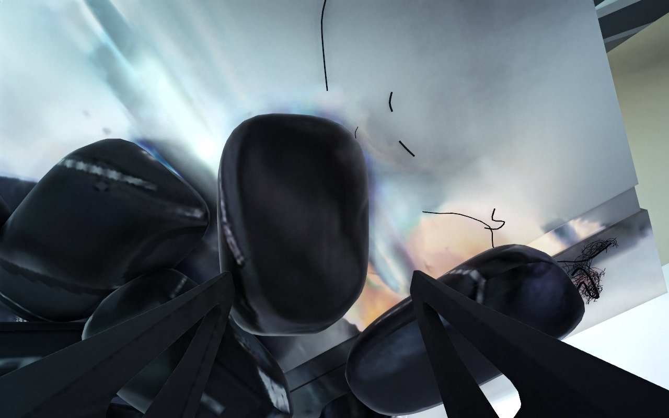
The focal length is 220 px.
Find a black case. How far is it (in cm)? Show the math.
Position in the image: (289, 288)
Edge pixels: (217, 224), (368, 224)
Size in pixels = 368 − 217 = 151 px
Physical size ≈ 8.0 cm
Distance = focal length × physical size ÷ size in pixels = 220 × 8.0 ÷ 151 = 11.7 cm
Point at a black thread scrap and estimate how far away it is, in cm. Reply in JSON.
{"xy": [576, 270], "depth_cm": 16.0}
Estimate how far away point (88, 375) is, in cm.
4.5
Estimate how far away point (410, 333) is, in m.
0.132
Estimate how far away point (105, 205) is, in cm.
10.4
